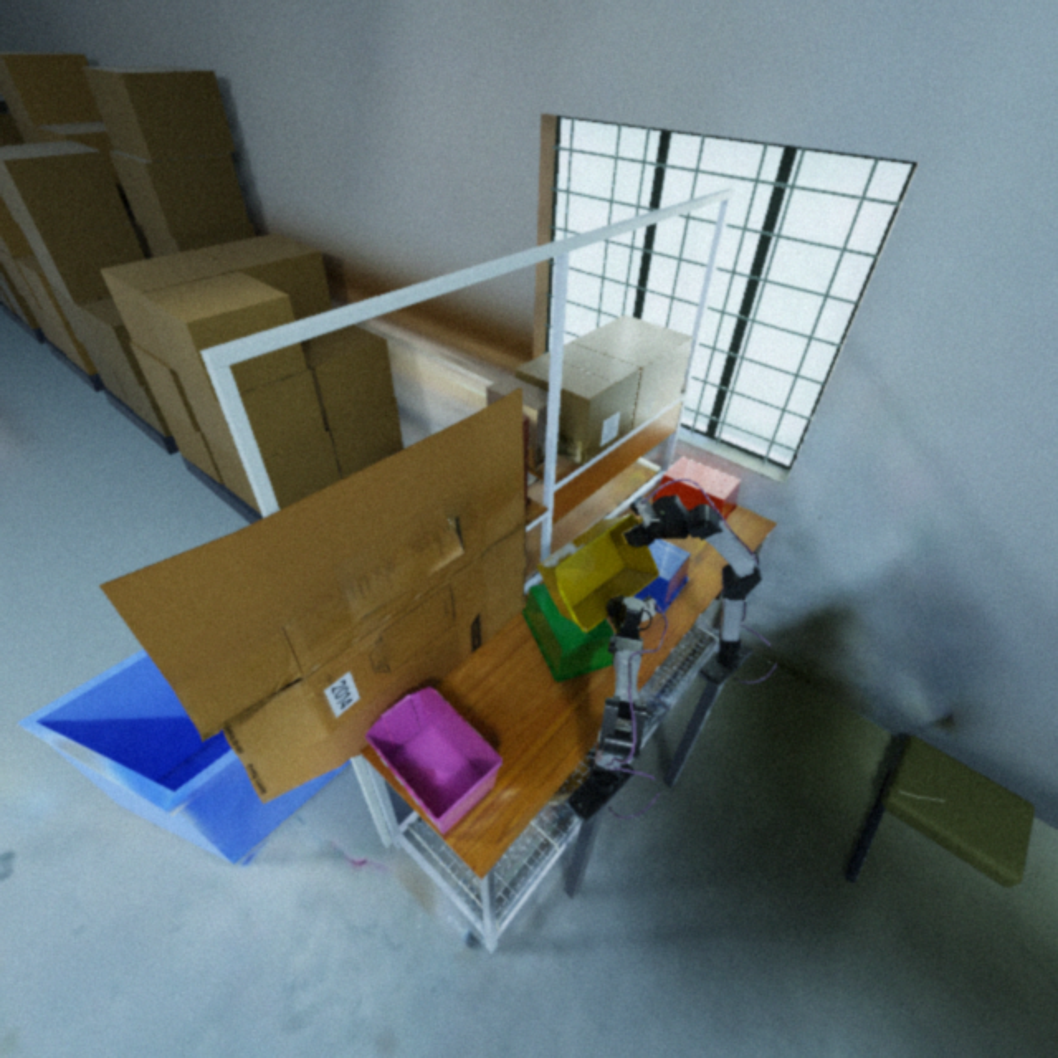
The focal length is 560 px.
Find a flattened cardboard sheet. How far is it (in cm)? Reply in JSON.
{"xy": [280, 673], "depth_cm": 126.2}
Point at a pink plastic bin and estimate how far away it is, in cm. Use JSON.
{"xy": [417, 731], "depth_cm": 166.0}
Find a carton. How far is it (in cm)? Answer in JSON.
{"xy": [660, 390], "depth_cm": 213.0}
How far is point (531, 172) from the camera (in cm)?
245.4
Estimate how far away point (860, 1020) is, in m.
1.897
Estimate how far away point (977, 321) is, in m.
1.719
